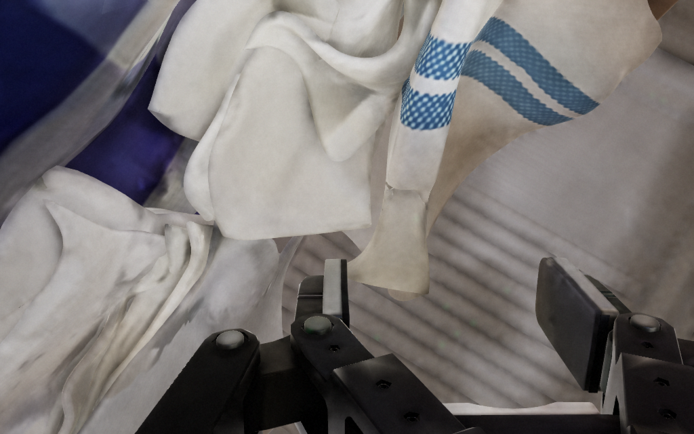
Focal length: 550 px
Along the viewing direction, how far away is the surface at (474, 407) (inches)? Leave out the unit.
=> 3.8
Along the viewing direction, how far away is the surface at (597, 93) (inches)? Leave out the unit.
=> 8.9
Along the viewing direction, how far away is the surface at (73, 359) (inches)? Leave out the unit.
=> 6.4
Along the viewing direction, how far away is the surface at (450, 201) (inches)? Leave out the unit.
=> 12.3
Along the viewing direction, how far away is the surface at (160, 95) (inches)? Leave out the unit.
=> 5.4
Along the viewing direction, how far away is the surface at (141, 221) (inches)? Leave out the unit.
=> 5.6
